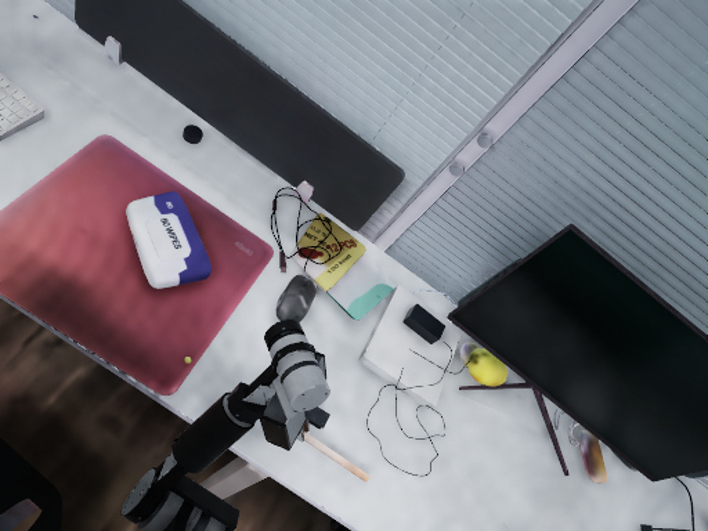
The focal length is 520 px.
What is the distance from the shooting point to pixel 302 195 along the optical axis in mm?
1266

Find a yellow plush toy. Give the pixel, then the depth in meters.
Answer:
(487, 368), 1.211 meters

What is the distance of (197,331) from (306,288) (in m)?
0.246

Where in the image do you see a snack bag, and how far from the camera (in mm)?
(347,253), 1234 mm

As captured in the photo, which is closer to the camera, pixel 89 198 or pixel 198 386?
pixel 198 386

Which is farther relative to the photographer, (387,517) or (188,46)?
(188,46)

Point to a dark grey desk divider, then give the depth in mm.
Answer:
[322, 148], 1147 mm

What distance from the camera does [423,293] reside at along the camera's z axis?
1.314 m

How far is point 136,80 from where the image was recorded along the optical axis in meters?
1.222

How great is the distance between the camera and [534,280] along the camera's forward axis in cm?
100.3

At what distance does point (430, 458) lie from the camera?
1105 millimetres

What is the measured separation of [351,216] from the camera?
1.254 meters

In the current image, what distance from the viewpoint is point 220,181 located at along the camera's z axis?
1196 millimetres

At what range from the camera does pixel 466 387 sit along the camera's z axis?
1.219m

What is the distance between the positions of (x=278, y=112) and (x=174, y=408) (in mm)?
637

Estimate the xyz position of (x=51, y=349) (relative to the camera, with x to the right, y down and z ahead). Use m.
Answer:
(-0.902, 0.250, 1.560)

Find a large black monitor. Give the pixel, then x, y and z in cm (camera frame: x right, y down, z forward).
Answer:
(656, 390), at (60.1, 24.9, 103.9)

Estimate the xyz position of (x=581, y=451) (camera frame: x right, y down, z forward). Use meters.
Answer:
(0.561, 0.459, 1.289)

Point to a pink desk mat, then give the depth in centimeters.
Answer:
(83,228), 99.9 centimeters

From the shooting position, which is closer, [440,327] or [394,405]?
[394,405]

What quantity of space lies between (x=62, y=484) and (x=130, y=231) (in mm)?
837

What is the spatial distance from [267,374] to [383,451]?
46.1 cm

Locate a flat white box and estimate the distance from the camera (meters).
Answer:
(380, 356), 1.132 meters
